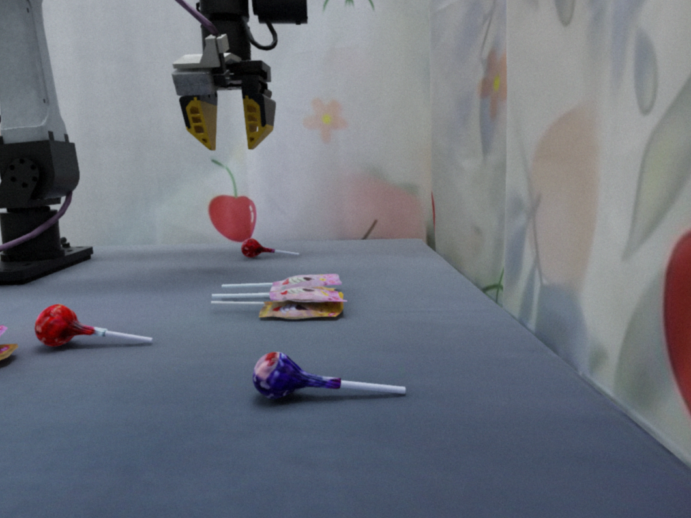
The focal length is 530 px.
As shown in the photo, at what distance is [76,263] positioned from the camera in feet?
2.342

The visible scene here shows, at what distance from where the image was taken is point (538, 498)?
18.6cm

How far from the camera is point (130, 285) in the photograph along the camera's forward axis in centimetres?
56.6

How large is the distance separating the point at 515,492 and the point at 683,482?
0.062m

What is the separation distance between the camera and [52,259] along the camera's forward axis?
0.651m

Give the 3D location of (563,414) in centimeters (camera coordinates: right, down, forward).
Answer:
(10.2, 7.3, 24.9)

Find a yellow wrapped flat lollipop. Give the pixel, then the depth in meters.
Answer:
(268,309), 0.432 meters

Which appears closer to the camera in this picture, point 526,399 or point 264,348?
point 526,399

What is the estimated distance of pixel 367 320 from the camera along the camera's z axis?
41.3 centimetres

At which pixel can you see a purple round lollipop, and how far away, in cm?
(272, 383), 26.3 cm

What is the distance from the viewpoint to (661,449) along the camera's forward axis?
0.711 ft

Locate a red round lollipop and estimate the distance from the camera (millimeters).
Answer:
(53, 327), 353 millimeters

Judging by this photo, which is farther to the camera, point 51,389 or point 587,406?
point 51,389

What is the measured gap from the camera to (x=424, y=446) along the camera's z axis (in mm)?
224

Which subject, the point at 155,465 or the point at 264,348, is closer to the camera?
the point at 155,465

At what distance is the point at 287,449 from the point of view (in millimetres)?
224

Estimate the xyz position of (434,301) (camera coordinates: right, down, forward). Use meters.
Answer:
(0.079, 0.038, 0.470)

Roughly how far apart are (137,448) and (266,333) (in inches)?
6.48

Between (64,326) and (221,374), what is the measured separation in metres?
0.127

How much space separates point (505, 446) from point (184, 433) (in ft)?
0.459
